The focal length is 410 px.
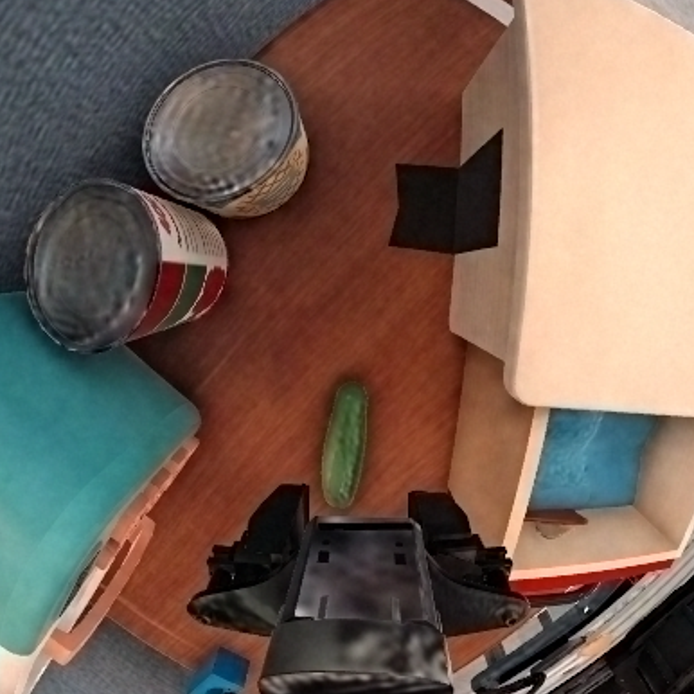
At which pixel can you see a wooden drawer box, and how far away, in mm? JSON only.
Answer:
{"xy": [637, 297], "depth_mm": 101}

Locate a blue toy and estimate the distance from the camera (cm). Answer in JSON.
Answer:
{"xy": [229, 666], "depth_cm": 23.5}

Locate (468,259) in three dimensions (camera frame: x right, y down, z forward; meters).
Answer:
(0.054, -0.040, 0.175)

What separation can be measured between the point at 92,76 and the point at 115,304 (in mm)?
90

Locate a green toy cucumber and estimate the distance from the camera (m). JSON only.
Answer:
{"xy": [344, 427], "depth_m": 0.198}

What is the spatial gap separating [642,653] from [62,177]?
1.747 feet

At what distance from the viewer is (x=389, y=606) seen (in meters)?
0.061

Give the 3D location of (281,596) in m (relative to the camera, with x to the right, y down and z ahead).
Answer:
(-0.018, 0.065, 0.092)

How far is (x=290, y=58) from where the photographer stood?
0.183m

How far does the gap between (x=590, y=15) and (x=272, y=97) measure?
0.120 m

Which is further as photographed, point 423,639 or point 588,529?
point 588,529

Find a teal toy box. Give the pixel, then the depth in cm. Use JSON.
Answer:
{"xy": [38, 486], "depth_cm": 8.5}

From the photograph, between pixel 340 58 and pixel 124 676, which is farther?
pixel 124 676

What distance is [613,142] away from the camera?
94 mm

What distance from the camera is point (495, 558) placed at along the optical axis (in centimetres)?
11.6

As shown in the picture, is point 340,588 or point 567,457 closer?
point 340,588

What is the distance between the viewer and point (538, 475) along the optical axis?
18.0 cm

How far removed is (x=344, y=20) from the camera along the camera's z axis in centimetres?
17.8

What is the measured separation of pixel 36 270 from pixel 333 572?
151 millimetres

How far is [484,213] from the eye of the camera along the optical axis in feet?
0.499

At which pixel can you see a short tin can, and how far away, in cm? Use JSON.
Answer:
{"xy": [240, 155], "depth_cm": 14.5}

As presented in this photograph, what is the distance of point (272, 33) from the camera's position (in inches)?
7.00
